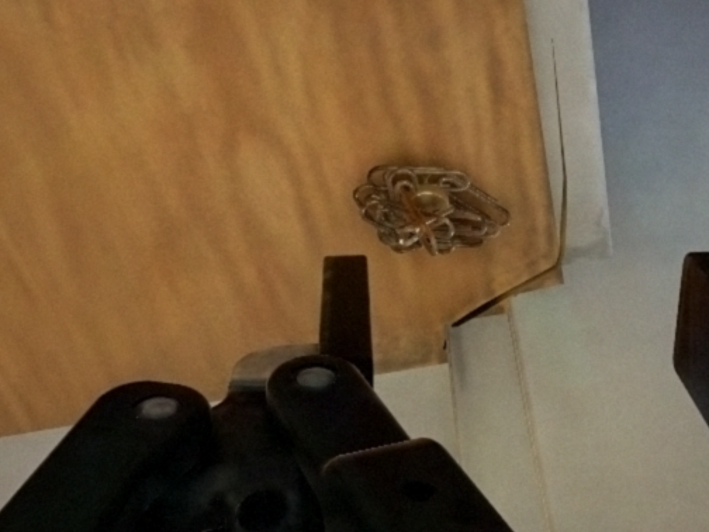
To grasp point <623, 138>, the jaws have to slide right.
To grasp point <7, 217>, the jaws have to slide left.
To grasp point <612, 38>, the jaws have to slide right.
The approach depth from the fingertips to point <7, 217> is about 9.9 centimeters.
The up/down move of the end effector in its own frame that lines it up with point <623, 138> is 2.3 centimeters down.
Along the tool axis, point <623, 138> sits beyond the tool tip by 17.1 centimeters.
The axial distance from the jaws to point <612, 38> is 23.9 centimeters.
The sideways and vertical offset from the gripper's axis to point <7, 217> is 11.9 centimeters left and 2.6 centimeters down.
